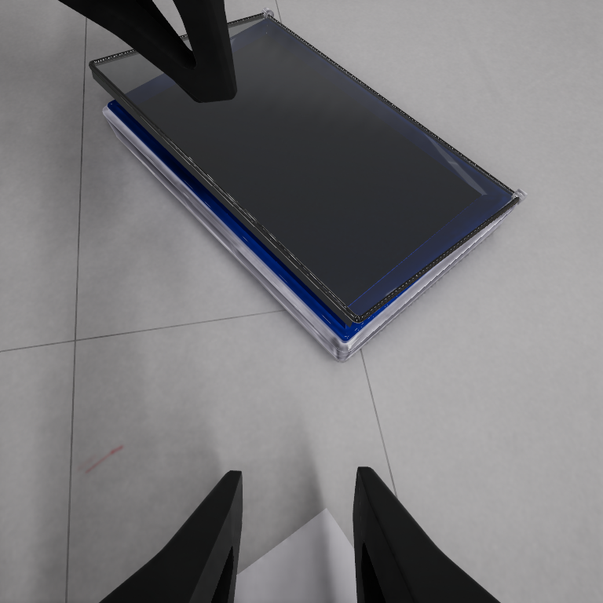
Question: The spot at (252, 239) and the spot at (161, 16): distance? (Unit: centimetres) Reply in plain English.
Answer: Straight-line distance, the spot at (252, 239) to the spot at (161, 16): 7.5 cm.

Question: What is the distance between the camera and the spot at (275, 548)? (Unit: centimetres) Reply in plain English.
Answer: Measured from the camera, the spot at (275, 548) is 13.1 cm away.

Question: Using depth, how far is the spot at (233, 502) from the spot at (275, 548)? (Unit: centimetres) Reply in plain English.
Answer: Measured in 3D, the distance from the spot at (233, 502) to the spot at (275, 548) is 4.9 cm.

